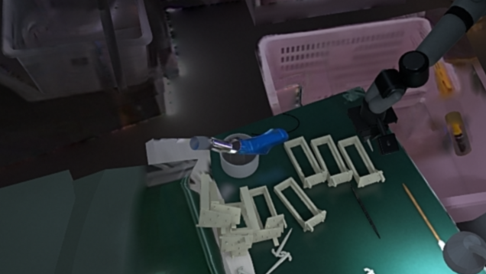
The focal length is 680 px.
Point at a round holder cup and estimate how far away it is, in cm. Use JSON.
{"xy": [234, 171], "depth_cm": 165.0}
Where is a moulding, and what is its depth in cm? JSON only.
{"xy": [205, 217], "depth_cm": 149.2}
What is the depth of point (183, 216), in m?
1.51
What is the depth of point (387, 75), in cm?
148.6
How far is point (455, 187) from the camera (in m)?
2.21
